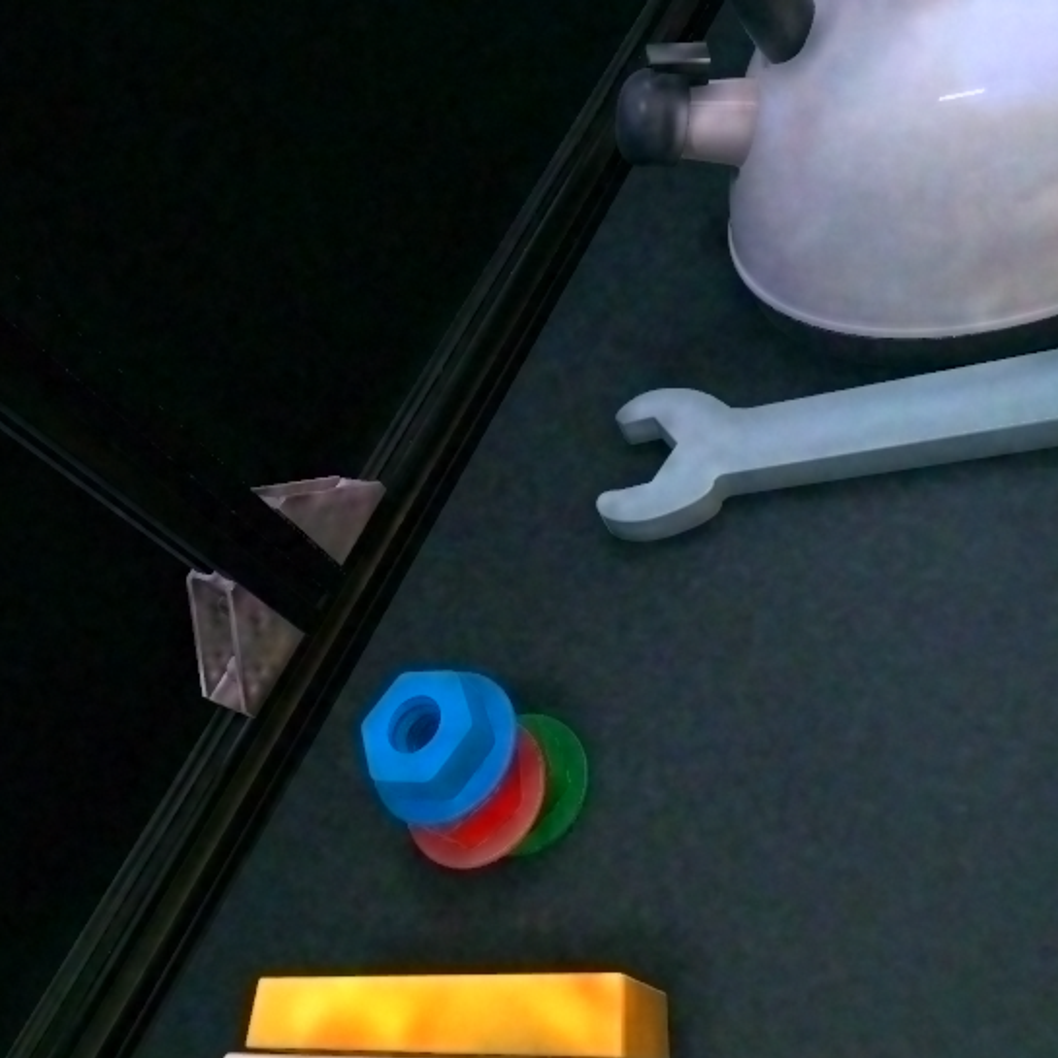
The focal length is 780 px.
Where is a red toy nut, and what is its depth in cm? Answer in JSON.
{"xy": [521, 800], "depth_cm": 16.4}
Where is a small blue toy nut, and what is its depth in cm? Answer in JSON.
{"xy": [472, 709], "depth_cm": 15.5}
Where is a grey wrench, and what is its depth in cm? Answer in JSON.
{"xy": [936, 433], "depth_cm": 17.4}
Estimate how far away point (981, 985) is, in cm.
13.0
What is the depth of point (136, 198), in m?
0.179
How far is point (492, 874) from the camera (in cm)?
17.6
